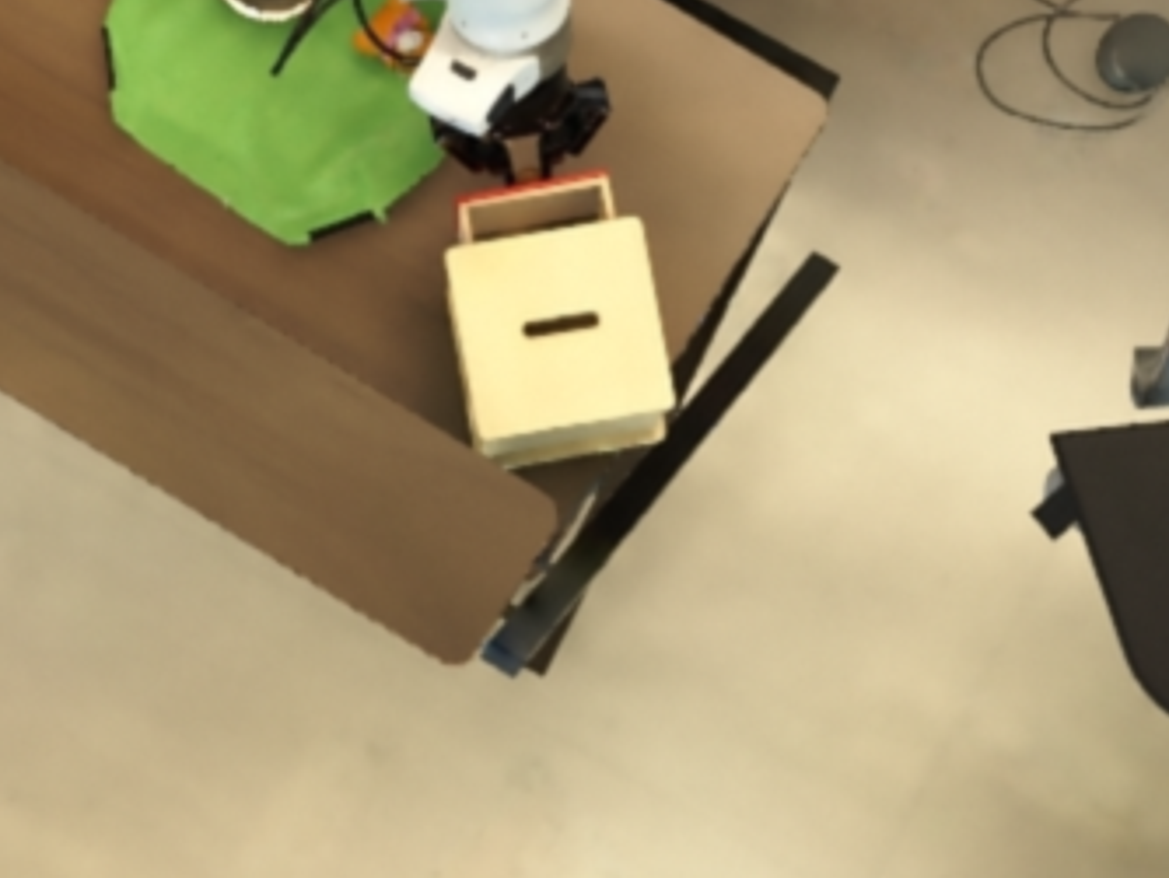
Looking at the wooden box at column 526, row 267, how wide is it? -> about 0.5 ft
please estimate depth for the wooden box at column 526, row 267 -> about 10.2 ft
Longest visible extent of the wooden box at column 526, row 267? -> about 0.7 ft
